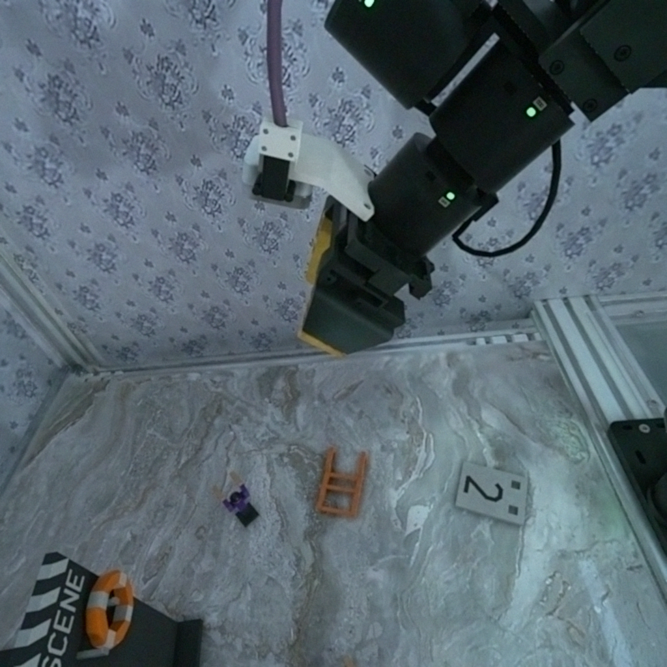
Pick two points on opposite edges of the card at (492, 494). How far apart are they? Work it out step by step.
True size ≈ 5.3 cm
Edges: (487, 516), (499, 470)
Size in pixels = √((499 − 487)² + (516 − 470)²) = 48 px
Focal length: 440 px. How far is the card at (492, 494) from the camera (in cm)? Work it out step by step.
Distance from the camera = focal length × true size ÷ size in pixels = 440 × 5.3 ÷ 48 = 48.6 cm
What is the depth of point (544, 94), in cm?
19.9
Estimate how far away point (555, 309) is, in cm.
64.4
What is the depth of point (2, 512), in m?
0.533
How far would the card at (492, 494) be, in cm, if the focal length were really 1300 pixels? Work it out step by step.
Distance from the camera = focal length × true size ÷ size in pixels = 1300 × 5.3 ÷ 48 = 143.5 cm
